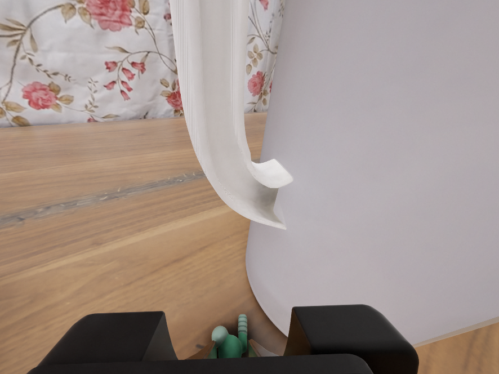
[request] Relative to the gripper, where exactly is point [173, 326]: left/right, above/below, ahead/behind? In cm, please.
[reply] left 4.3 / up 0.1 / forward 1.4
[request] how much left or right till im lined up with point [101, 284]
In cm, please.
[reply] left 10.7
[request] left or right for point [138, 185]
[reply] left
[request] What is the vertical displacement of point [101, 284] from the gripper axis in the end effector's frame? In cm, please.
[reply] up 1.9
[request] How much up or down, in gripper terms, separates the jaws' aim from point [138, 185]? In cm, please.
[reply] up 7.9
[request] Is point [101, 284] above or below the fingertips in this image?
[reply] above
